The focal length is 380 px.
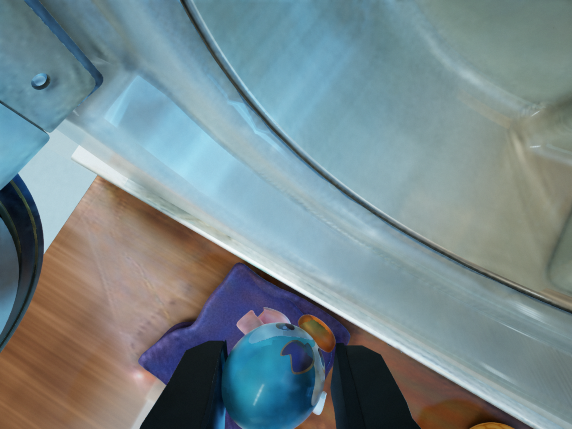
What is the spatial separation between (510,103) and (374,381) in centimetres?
15.5

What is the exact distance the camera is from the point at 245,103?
135mm

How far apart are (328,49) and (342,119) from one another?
0.029 m

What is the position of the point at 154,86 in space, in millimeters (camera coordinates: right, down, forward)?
(-43, -42, 123)

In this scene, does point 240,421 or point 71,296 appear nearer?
point 240,421

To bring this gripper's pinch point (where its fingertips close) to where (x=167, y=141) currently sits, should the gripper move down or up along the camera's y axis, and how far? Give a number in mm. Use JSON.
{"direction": "up", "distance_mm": 79}

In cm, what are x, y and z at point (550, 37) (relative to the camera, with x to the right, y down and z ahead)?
(10.7, -7.1, 15.1)

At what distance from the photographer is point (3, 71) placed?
8.3 cm

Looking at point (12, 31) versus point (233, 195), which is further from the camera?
point (233, 195)

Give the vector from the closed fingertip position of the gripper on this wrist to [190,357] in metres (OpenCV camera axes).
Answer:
(-0.029, -0.007, -0.015)

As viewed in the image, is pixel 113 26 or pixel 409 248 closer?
pixel 113 26

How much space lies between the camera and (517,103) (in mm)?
186

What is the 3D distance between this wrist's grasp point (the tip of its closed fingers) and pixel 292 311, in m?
0.120

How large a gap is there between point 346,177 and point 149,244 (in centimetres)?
17.5

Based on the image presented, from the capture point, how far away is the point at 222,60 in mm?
121

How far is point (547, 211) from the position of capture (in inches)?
6.92

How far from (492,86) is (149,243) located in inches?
9.53

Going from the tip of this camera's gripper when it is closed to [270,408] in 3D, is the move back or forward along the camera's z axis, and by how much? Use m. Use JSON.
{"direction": "back", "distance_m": 0.025}

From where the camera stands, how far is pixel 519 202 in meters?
0.180

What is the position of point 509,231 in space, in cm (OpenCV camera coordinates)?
(10.5, 0.8, 17.7)

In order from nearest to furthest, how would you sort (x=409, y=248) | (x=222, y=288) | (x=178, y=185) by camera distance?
(x=178, y=185) < (x=409, y=248) < (x=222, y=288)

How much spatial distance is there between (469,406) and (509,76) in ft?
0.704

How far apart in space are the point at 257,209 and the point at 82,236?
181mm

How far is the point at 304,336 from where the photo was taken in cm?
12.2

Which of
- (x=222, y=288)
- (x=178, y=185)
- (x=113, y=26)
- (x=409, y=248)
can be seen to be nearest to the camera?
(x=113, y=26)

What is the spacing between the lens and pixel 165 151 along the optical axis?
137 mm

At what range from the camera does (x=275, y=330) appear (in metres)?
0.121
